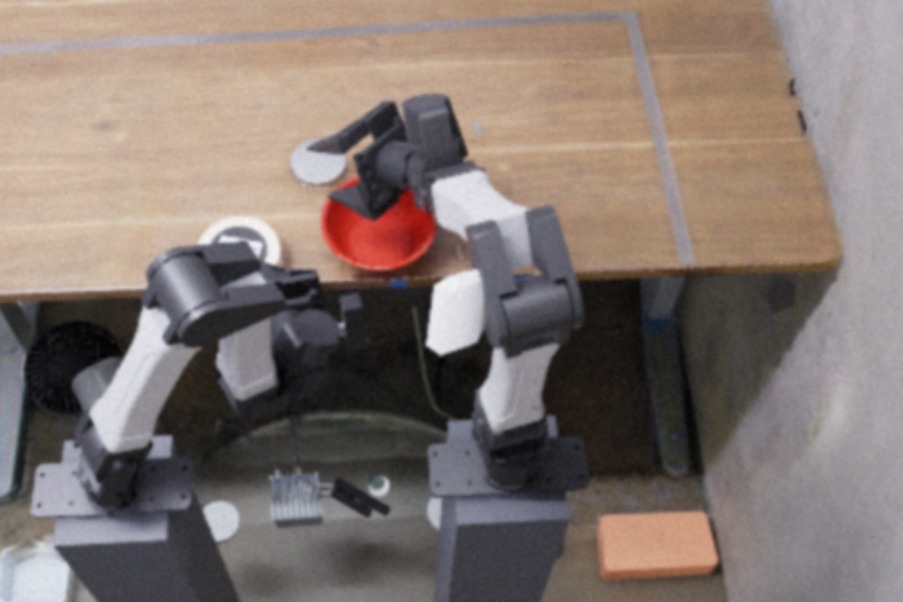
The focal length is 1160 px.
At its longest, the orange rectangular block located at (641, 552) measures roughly twenty-two centimetres.
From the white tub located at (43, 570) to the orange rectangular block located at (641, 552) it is one hundred seventeen centimetres.
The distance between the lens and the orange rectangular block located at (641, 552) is two hundred twenty-four centimetres.
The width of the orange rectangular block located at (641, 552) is twelve centimetres.
